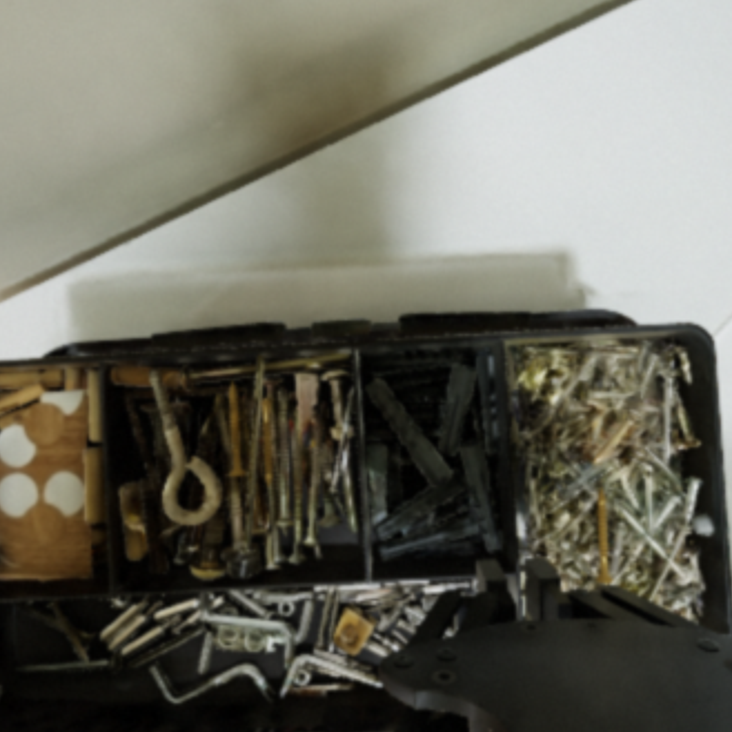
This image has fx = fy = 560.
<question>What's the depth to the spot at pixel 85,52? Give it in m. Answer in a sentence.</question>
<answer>The range from the camera to the spot at pixel 85,52 is 0.213 metres.</answer>
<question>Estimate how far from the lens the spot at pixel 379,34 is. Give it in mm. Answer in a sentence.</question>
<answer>The estimated depth of the spot at pixel 379,34 from the camera is 308 millimetres.</answer>
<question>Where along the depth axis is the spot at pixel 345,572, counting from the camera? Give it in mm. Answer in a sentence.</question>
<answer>Relative to the camera, the spot at pixel 345,572 sits at a depth of 224 millimetres.</answer>
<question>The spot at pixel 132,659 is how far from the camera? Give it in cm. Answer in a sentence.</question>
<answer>The distance between the lens and the spot at pixel 132,659 is 24.0 centimetres.</answer>
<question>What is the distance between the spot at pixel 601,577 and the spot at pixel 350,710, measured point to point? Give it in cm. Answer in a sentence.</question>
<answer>Between the spot at pixel 601,577 and the spot at pixel 350,710, the distance is 11.3 centimetres.</answer>
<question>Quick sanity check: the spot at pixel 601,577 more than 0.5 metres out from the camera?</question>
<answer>no</answer>
